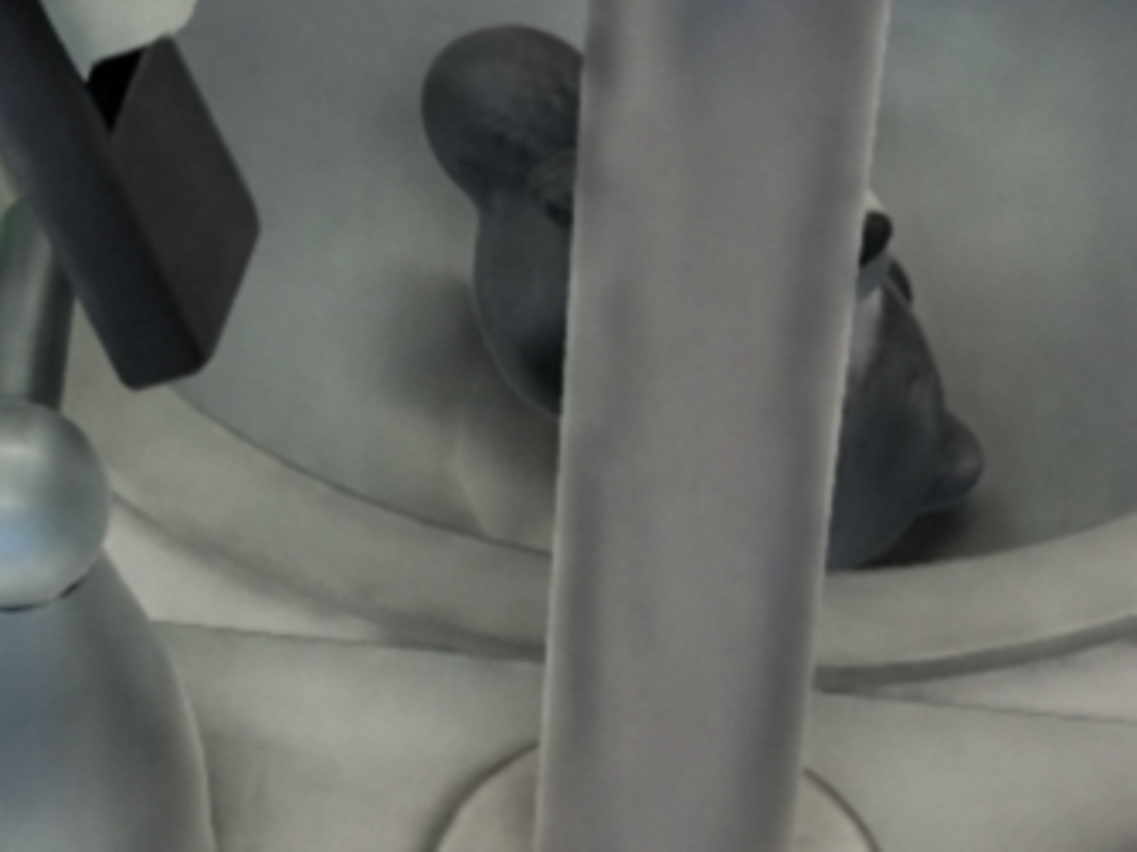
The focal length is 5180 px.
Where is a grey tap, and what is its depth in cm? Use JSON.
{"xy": [663, 476], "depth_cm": 35.5}
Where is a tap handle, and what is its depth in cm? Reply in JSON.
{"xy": [8, 762], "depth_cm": 38.8}
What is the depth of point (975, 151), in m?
0.557
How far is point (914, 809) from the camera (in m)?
0.417
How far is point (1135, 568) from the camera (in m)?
0.449
